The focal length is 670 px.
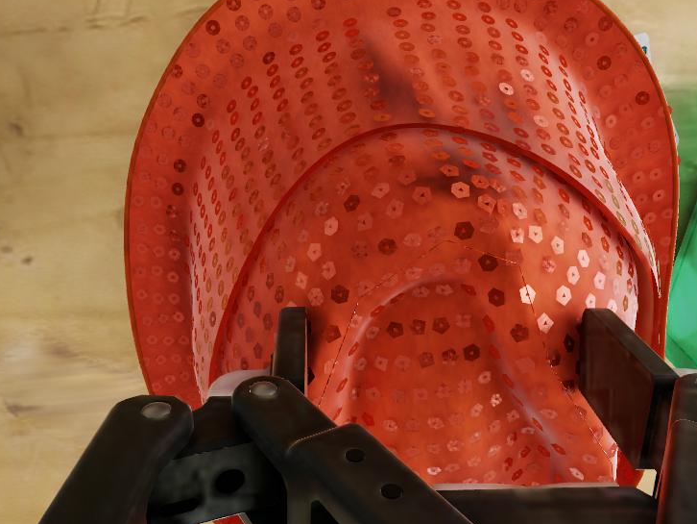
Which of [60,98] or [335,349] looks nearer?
[335,349]

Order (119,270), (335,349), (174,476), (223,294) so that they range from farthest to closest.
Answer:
(119,270)
(223,294)
(335,349)
(174,476)

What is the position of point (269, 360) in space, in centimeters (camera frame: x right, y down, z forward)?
(-2.1, 2.6, 17.6)

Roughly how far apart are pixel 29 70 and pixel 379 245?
0.21 meters

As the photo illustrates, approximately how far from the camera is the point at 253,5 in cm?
21.5

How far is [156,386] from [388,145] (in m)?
0.15

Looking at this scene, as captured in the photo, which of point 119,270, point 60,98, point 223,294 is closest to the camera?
point 223,294

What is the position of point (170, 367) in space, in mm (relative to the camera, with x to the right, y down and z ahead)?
(-69, 41, 261)

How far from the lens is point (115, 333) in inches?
13.00

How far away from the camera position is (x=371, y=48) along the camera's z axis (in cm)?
19.9

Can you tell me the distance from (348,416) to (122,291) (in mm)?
177

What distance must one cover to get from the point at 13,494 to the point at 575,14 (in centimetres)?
35.0

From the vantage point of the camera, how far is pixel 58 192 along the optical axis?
12.07 inches

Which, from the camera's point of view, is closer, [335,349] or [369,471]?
[369,471]

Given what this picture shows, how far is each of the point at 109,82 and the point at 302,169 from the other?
157mm

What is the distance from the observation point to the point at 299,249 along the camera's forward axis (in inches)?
6.63

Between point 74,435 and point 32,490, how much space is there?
42 millimetres

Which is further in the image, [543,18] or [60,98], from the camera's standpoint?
[60,98]

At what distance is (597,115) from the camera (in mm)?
230

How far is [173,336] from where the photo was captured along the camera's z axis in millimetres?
257

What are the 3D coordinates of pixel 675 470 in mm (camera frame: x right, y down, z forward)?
(45, 29, 94)

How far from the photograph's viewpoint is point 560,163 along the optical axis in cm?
18.0

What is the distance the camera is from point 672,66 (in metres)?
0.31
